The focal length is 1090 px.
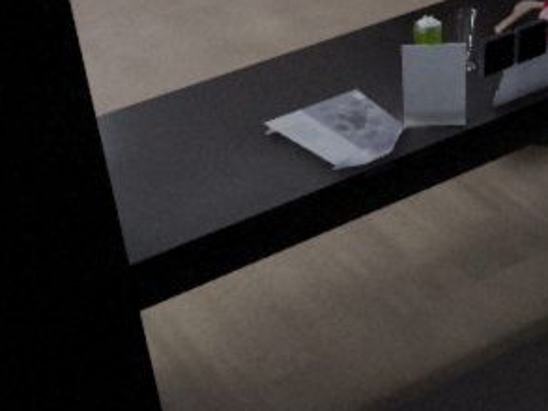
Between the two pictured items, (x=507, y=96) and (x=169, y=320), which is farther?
(x=169, y=320)

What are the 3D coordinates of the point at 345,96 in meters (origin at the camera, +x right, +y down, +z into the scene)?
(0.179, -0.274, 2.753)

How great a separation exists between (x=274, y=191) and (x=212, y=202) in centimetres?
14.1

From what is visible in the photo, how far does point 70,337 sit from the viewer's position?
7.334ft

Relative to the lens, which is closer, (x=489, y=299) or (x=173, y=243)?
(x=173, y=243)

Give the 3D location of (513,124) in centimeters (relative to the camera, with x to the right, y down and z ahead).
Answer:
(60.5, -20.6, 274.3)

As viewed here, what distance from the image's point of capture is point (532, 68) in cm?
263.6

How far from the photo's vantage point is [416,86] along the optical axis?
2601mm

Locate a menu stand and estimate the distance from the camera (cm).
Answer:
[438, 79], 258.1 cm

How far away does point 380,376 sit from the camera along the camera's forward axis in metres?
3.008

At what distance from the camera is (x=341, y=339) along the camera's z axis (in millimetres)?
3147

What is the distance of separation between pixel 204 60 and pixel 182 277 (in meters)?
2.303

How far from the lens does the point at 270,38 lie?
185.80 inches

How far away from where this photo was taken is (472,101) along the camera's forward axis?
8.891 feet

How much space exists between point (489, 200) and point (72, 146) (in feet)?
6.368

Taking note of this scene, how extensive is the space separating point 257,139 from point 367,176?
303 millimetres

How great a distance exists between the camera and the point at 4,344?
216.2 cm

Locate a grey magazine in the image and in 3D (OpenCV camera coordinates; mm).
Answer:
(358, 131), at (201, -176, 2610)

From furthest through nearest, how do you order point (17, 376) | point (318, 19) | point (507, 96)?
point (318, 19)
point (507, 96)
point (17, 376)
